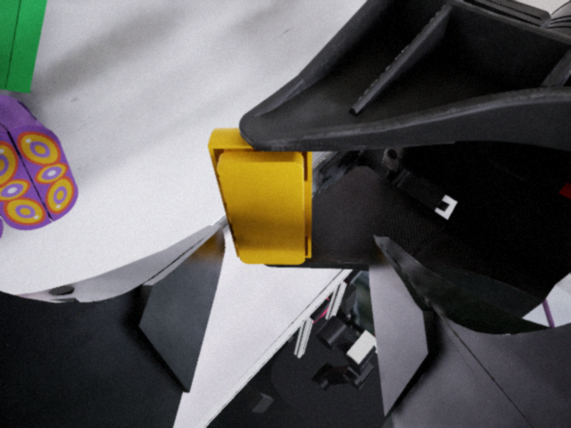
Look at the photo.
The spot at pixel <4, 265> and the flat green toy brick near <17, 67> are 0.15 m apart.
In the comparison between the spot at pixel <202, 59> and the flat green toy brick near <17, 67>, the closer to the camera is the flat green toy brick near <17, 67>.
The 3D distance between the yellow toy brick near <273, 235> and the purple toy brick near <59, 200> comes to 0.14 m.
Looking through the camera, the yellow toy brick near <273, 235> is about 0.15 m away.
